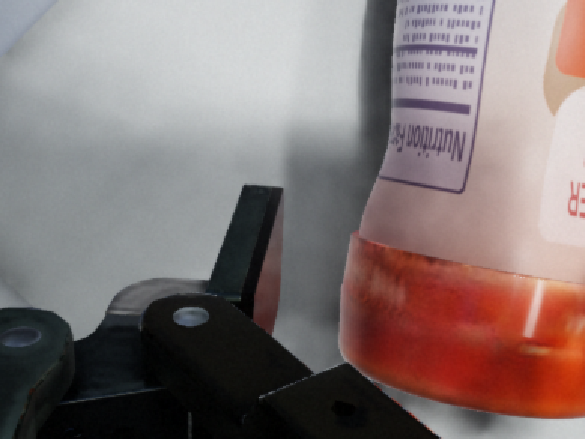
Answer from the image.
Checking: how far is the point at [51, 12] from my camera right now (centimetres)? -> approx. 27.1 centimeters
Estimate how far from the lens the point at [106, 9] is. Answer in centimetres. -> approx. 27.1 centimeters
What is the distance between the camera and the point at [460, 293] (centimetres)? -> approx. 21.0 centimeters
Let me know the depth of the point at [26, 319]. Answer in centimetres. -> approx. 11.1 centimeters
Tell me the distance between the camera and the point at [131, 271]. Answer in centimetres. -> approx. 27.7 centimeters
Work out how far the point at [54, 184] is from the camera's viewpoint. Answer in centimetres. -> approx. 27.4 centimeters
